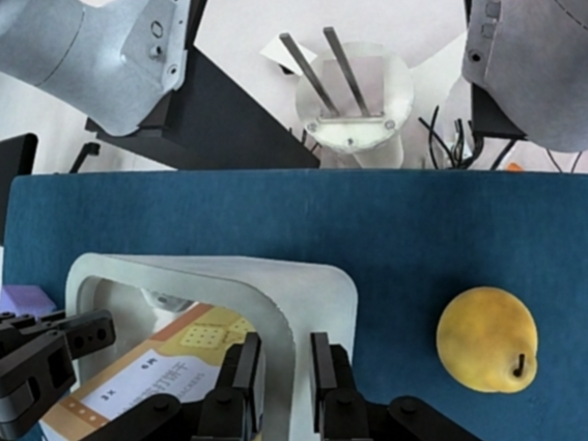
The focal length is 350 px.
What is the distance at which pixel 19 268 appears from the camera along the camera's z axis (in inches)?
19.75

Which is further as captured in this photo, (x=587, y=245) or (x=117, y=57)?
(x=117, y=57)

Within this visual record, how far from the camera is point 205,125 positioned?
48.3cm

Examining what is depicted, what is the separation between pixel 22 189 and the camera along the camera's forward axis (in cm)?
52.3

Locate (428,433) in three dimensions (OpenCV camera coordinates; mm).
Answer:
(36, 57, 78)

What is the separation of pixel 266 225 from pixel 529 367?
0.252 meters

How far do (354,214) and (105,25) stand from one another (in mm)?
331

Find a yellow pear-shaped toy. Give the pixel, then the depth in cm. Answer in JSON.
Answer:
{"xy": [498, 354], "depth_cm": 17.0}

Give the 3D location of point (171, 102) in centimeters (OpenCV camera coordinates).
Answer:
(-14.8, -14.0, 38.8)

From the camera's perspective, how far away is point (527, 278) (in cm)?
24.7

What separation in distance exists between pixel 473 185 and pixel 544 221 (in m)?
0.073

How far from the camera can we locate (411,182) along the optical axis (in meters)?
0.292

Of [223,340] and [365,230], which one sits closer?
[223,340]

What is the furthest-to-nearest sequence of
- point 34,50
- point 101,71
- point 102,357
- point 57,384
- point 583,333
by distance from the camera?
point 101,71 → point 34,50 → point 583,333 → point 102,357 → point 57,384

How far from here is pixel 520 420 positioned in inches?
9.10

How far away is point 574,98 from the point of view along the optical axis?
0.176 meters

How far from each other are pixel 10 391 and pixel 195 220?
0.289 m

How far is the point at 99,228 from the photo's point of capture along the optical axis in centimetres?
42.2
